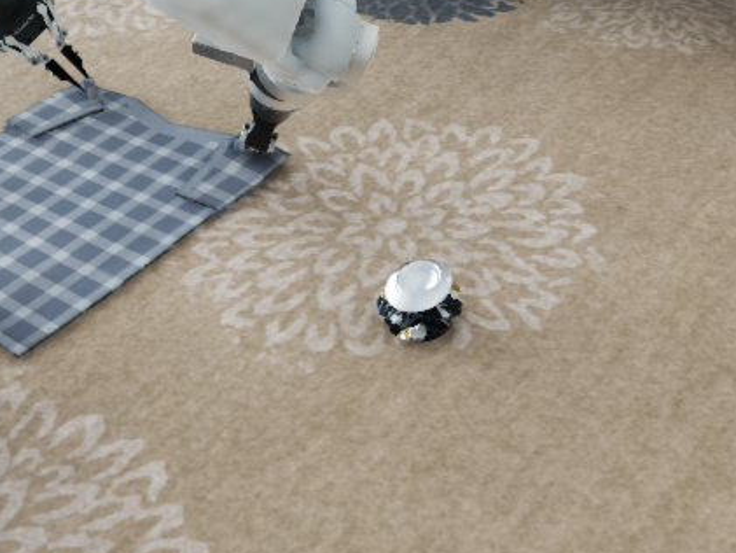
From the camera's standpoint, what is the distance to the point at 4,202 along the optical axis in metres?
1.425

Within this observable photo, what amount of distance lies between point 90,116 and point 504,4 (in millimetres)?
568

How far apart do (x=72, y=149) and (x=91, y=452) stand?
1.597ft

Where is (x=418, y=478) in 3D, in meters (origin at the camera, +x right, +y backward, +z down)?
(0.042, -1.089, 0.167)

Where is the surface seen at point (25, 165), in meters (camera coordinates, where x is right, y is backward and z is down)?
(-0.386, -1.480, -0.125)

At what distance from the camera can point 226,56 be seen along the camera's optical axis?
4.029 feet

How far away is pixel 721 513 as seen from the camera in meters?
1.046

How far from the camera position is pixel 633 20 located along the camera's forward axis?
169.5cm

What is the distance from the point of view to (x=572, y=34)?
1.673 metres

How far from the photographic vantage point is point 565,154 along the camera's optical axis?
57.39 inches

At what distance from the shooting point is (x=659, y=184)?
1405 mm

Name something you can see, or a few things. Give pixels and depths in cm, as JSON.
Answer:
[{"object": "small crumpled container", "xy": [420, 305], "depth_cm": 119.4}]

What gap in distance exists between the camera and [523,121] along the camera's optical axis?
1515 mm

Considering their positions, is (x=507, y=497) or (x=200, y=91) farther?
(x=200, y=91)

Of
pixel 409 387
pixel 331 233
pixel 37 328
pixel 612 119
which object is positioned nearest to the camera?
pixel 409 387

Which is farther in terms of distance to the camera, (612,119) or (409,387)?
(612,119)

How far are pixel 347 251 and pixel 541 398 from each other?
0.926 feet

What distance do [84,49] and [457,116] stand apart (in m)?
0.510
